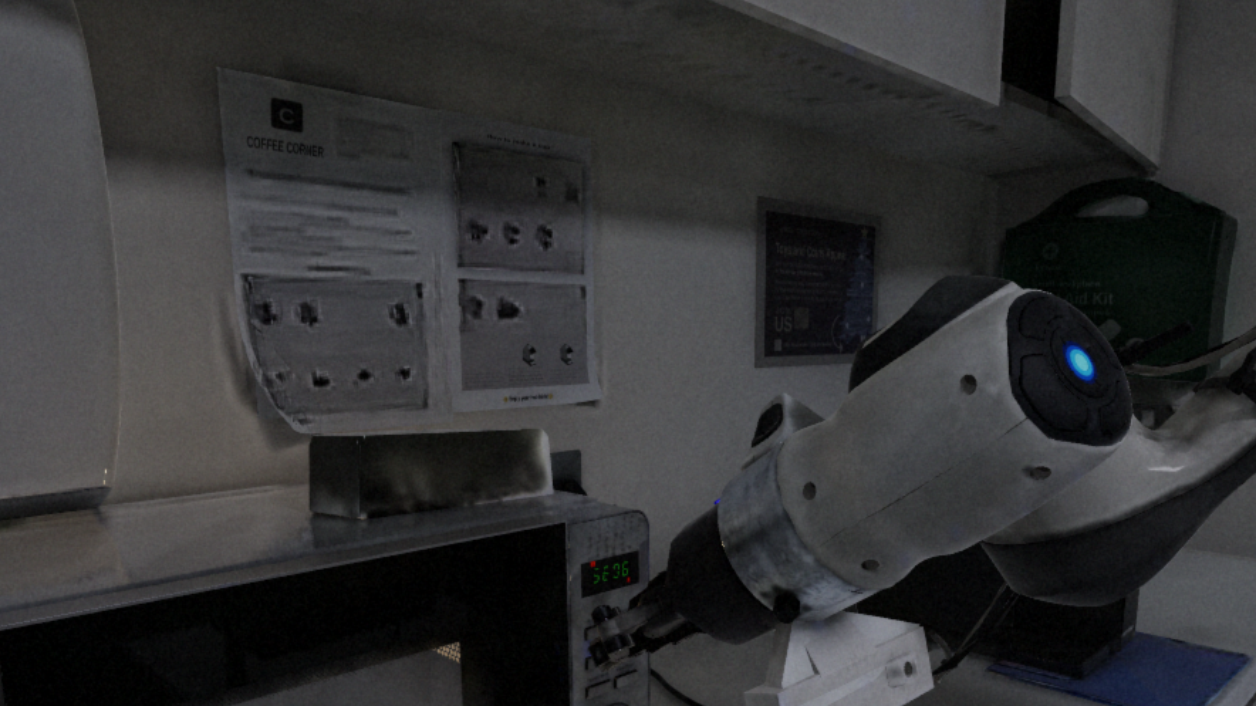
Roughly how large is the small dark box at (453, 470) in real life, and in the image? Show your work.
Real span ≈ 17.8 cm
Edges: (308, 477), (550, 467)
Span in pixels = √((550 - 308)² + (477 - 467)²) = 242 px
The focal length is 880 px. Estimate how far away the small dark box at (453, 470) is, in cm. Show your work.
Distance from the camera = focal length × real span / span in pixels = 880 × 17.8 / 242 = 64.7 cm
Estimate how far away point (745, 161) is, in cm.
115.6
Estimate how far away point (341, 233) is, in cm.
78.4
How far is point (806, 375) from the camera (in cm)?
130.7
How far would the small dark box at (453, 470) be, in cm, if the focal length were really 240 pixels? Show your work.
Distance from the camera = focal length × real span / span in pixels = 240 × 17.8 / 242 = 17.7 cm
